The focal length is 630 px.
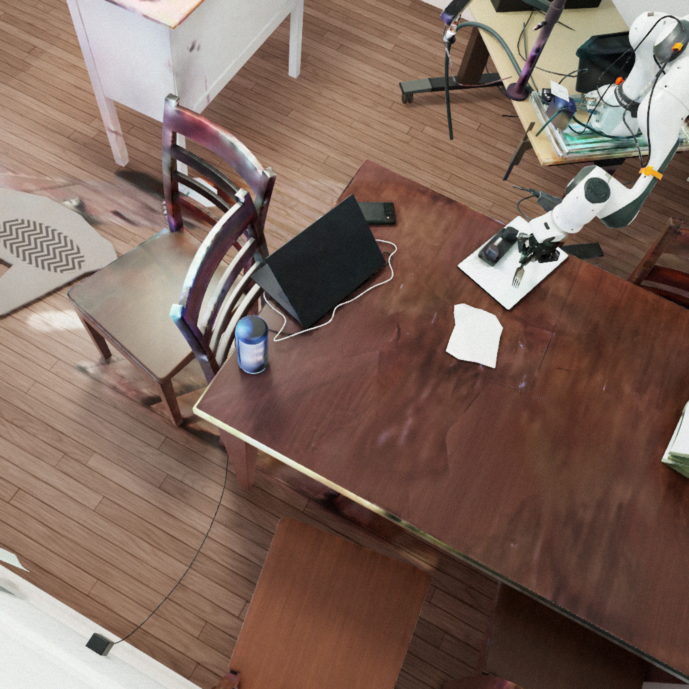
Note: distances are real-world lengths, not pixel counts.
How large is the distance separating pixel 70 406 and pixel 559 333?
5.690 feet

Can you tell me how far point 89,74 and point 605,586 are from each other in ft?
8.094

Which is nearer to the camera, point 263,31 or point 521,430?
point 521,430

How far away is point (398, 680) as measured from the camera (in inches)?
80.40

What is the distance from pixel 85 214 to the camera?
2742 mm

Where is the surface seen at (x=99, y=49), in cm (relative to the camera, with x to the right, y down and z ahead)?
(-89.4, -107.8, 231.4)

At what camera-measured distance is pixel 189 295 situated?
5.039ft

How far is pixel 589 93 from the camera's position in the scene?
218.7 centimetres

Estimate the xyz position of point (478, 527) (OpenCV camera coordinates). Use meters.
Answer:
(0.325, 0.444, 1.532)

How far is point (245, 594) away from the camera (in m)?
2.112

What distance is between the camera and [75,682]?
1.112m

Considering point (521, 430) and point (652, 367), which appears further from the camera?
point (652, 367)

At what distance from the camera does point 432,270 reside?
1867 millimetres

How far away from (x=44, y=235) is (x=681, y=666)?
103.41 inches

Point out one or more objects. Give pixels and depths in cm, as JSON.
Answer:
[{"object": "laptop", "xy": [320, 282], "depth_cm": 171.8}, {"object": "white flat sheet", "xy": [473, 346], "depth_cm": 175.8}, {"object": "chair", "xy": [155, 277], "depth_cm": 211.9}]

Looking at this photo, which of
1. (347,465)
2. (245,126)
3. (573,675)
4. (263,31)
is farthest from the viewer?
(245,126)

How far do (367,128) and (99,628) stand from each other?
2.452 meters

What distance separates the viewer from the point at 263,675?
1617 mm
